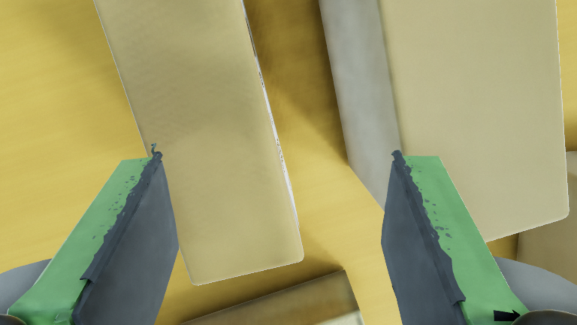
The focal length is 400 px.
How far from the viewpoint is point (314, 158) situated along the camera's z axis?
0.246 metres

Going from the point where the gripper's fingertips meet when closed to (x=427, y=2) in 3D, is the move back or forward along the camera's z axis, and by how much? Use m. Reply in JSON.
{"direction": "forward", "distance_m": 0.028}

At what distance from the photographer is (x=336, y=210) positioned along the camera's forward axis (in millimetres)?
255

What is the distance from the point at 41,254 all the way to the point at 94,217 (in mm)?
235

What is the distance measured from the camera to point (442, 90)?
0.119m

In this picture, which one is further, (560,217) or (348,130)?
(348,130)

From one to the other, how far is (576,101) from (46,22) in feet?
1.013

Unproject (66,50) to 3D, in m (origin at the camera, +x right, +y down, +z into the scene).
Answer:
(-0.123, -0.062, 0.224)

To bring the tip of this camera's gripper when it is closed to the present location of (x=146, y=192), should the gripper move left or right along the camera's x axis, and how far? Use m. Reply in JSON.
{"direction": "left", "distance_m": 0.023}

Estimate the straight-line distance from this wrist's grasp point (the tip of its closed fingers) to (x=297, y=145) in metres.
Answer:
0.159

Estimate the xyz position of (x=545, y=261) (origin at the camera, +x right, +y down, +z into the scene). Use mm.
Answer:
(150, 58, 236)

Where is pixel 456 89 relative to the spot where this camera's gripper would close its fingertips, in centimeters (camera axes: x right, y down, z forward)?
(5.1, -2.8, 3.4)

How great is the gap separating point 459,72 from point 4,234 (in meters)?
0.270

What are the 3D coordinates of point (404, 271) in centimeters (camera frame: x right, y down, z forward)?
(2.0, 1.9, 7.0)

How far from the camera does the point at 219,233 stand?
0.454ft

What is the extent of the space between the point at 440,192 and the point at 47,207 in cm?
24.9

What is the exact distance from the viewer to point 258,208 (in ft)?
0.444

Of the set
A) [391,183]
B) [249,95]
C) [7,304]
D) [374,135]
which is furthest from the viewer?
[374,135]

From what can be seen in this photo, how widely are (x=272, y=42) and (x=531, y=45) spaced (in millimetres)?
140

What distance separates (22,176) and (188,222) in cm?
16.2

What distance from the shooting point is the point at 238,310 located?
10.19 inches

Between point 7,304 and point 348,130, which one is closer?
point 7,304

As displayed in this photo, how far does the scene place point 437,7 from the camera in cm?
11.3

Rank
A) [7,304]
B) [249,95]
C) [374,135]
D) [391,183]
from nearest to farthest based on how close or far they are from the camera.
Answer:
[7,304] < [391,183] < [249,95] < [374,135]

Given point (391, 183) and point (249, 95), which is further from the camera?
point (249, 95)

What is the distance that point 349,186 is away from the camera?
25.1 centimetres

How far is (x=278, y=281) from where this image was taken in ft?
0.872
